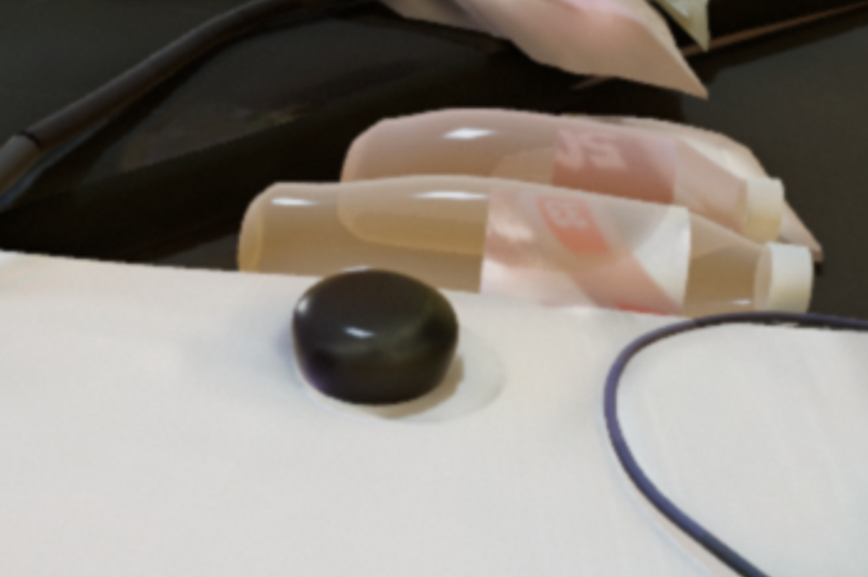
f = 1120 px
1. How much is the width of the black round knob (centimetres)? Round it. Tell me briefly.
Approximately 5 cm.
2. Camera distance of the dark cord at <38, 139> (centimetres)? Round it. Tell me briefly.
That's 39 cm.
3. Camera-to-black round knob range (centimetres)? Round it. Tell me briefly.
Around 33 cm.
